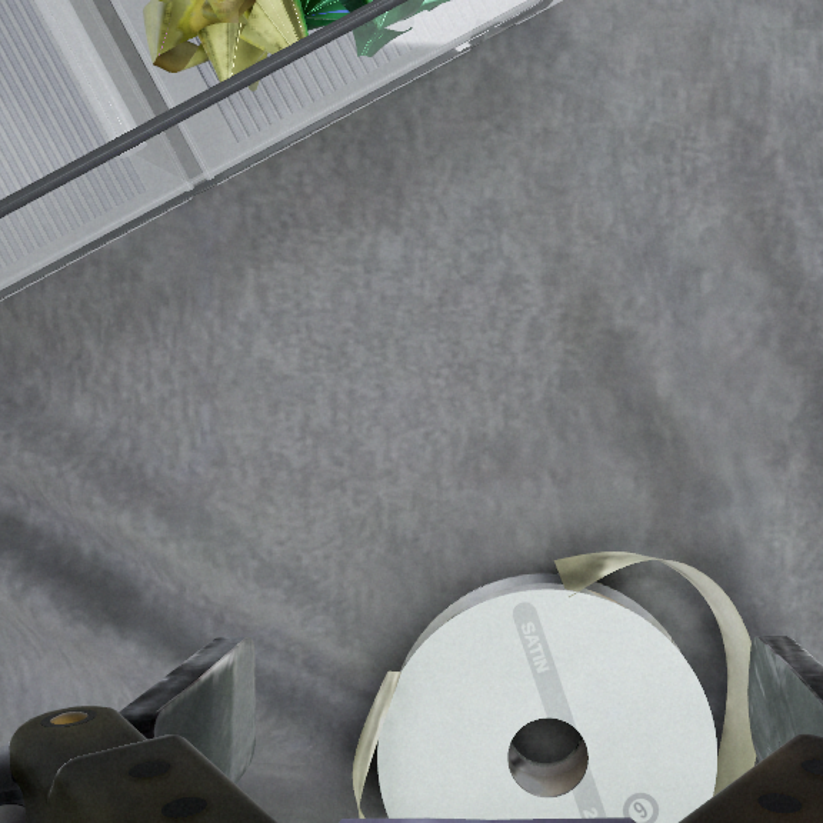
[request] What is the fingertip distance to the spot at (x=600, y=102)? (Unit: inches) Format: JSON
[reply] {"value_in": 5.8}
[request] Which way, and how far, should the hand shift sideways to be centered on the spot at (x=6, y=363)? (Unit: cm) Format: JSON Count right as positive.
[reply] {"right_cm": -13.4}
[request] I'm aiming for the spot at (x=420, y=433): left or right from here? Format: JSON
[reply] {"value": "left"}
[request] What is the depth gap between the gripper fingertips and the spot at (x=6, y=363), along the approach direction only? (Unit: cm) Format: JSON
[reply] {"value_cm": 6.8}
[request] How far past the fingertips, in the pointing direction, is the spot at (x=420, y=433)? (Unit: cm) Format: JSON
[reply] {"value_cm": 6.7}
